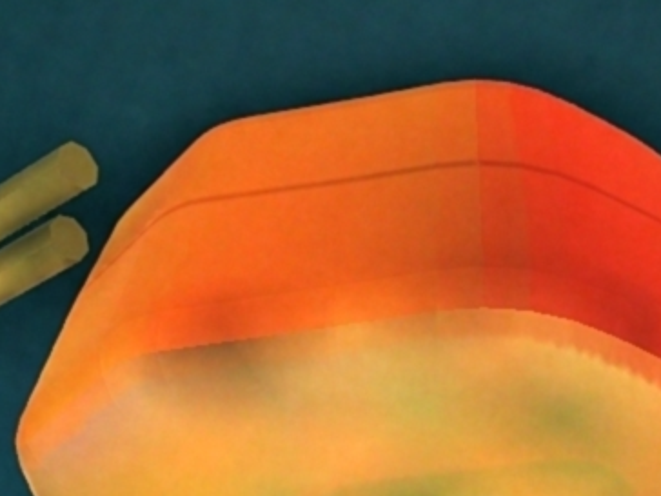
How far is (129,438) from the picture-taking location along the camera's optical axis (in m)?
0.098

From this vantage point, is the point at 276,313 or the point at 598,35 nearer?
the point at 276,313

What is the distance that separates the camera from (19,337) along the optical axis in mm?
142

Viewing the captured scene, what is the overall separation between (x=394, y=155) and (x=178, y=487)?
0.100ft

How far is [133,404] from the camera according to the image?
0.097m

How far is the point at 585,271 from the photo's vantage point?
97 mm

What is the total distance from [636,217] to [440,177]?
0.016 m

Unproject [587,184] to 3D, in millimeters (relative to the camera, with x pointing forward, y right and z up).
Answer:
(107, 20, 5)

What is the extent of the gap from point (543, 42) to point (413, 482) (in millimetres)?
42

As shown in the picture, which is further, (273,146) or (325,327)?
(273,146)

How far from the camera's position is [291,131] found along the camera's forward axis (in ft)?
0.382

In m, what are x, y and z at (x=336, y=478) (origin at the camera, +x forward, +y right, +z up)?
(0.100, 0.000, -0.017)

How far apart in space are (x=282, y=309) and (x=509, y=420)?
1.8 cm

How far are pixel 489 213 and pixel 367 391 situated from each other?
0.053 feet

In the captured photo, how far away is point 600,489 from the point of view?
0.326 ft

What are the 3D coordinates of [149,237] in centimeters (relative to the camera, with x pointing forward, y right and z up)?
(10.9, -1.4, 0.1)

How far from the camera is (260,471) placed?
10.0 centimetres

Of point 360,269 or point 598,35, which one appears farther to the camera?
point 598,35

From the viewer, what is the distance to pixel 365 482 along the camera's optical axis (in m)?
0.101

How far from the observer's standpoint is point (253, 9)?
0.120m

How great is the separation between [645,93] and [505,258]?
35 millimetres
